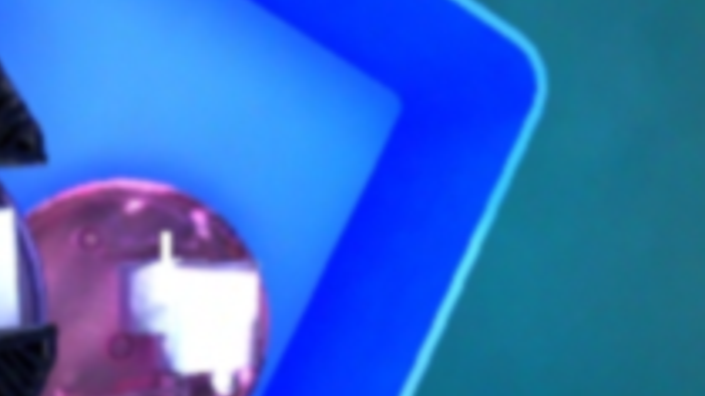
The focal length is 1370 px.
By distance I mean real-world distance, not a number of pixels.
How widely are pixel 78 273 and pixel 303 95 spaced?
0.229ft

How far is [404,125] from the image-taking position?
13.40 inches

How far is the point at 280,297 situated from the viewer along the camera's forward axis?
331mm

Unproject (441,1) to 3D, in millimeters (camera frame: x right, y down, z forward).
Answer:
(19, -42, 293)

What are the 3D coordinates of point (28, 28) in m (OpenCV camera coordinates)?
(-0.071, -0.037, 0.308)

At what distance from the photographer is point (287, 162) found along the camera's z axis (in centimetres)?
33.2

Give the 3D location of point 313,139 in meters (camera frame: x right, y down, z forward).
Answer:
(-0.009, -0.014, 0.336)

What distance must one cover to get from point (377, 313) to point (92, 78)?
0.273 ft

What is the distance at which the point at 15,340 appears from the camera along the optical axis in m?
0.179

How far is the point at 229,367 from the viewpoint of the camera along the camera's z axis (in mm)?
296

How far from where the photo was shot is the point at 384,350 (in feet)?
0.969

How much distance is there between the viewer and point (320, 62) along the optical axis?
0.337 meters

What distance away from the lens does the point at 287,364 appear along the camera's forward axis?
0.326 m

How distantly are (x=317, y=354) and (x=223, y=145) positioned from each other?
0.176ft

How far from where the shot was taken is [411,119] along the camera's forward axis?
339mm
